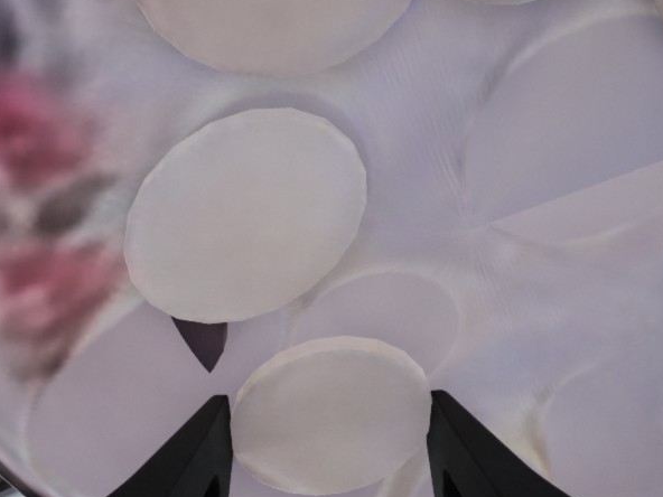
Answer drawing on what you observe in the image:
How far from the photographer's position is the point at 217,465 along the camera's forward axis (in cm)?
9.5

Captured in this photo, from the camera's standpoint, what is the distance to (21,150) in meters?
0.09

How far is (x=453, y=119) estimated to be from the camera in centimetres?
10.7

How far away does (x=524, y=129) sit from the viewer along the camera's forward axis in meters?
0.11

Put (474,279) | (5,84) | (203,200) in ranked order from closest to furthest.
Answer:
(5,84)
(203,200)
(474,279)

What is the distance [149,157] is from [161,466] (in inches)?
2.24

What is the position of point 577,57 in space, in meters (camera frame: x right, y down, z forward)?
(0.048, -0.037, 0.101)

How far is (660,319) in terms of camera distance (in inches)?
5.20

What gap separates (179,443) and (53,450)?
4.9cm

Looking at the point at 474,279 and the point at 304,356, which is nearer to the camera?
the point at 304,356

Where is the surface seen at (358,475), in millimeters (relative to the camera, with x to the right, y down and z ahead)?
(6, 49, 114)

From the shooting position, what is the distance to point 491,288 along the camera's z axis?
0.13 m

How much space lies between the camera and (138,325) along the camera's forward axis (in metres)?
0.12

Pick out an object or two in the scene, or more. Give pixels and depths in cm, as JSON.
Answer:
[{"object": "slice", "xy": [317, 432], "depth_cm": 10.8}]

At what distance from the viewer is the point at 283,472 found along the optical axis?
113mm

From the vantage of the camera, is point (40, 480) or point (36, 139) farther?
point (40, 480)

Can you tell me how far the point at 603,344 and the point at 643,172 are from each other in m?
0.05

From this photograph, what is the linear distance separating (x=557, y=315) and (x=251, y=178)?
3.30 inches
